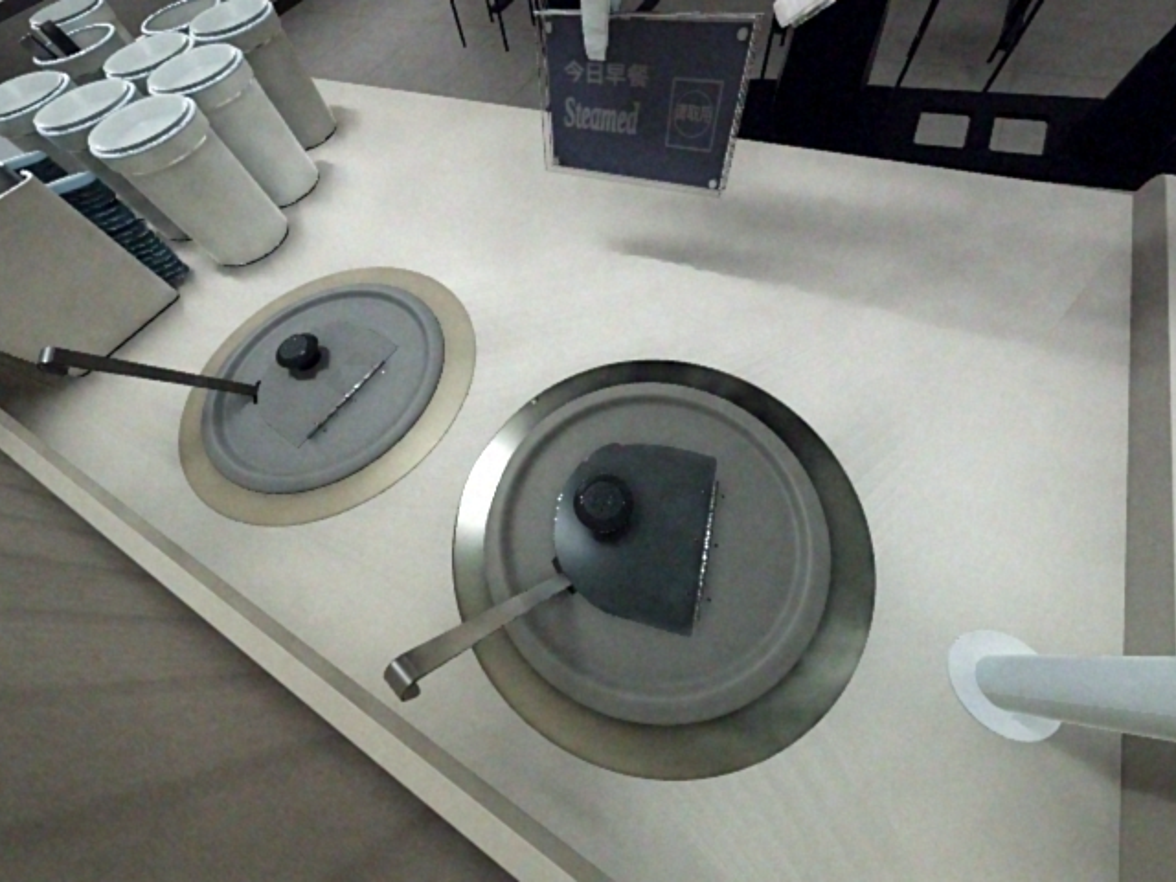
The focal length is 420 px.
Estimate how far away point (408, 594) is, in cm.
31.4
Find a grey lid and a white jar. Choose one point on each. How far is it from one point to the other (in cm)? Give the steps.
Grey lid: pixel (302, 430), depth ≈ 39.0 cm
White jar: pixel (236, 236), depth ≈ 48.8 cm
Difference across the image ≈ 27.1 cm
Depth difference = 48.8 − 39.0 = 9.8 cm
Total distance = √(difference across the image² + depth difference²) = √(27.1² + 9.8²) = 28.8 cm
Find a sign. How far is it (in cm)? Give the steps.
Pixel: (667, 113)
Edges: (540, 100), (743, 105)
Span in the image = √((743 − 540)² + (105 − 100)²) = 203 px
True span ≈ 16.3 cm
Distance from the camera = focal length × true span / span in the image = 420 × 16.3 / 203 = 33.7 cm
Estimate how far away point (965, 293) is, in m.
0.37
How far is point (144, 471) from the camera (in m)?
0.40
